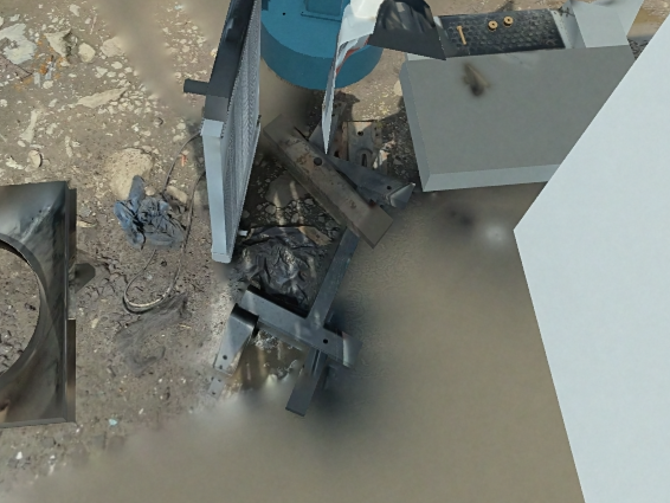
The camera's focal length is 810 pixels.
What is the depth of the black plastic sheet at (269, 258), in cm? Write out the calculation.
Physical span ~ 33.0 cm
Opposite edges: (242, 245), (320, 282)
Apparent span = sqrt((320 - 242)**2 + (282 - 245)**2) = 86 px
Distance from the camera = focal length * physical span / apparent span = 810 * 33.0 / 86 = 310.8 cm
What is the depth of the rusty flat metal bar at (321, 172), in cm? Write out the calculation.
Physical span ~ 64.2 cm
Opposite edges: (270, 122), (384, 235)
Apparent span = sqrt((384 - 270)**2 + (235 - 122)**2) = 161 px
Distance from the camera = focal length * physical span / apparent span = 810 * 64.2 / 161 = 323.0 cm
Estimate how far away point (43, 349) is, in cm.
284.7
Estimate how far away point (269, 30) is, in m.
3.24
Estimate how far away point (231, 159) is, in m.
2.60
